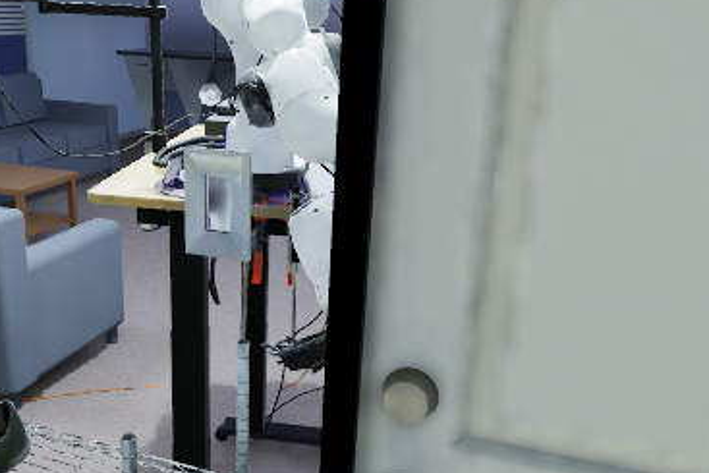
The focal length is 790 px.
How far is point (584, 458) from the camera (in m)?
0.820
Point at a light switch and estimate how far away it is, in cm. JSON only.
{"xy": [230, 201], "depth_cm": 88.0}
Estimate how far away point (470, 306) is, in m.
0.805
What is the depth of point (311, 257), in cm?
102.0
